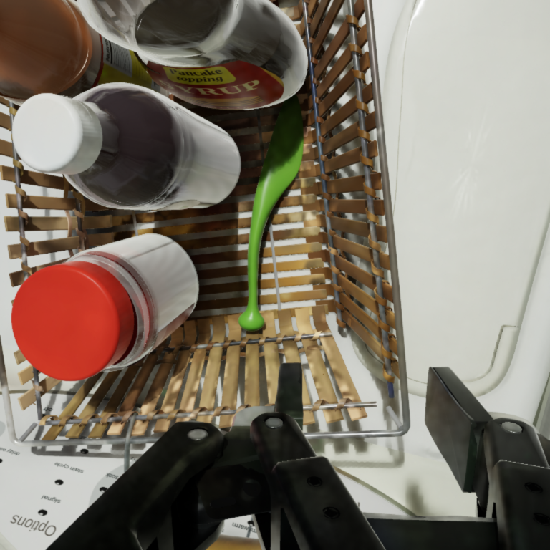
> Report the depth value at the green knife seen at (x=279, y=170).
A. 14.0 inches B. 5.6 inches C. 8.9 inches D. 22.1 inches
A. 14.0 inches
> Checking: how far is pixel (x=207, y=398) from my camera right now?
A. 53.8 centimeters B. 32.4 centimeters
B. 32.4 centimeters
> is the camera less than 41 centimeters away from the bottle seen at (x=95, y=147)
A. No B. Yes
B. Yes
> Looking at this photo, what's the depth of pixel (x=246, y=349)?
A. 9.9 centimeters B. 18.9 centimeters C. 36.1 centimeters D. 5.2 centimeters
C. 36.1 centimeters
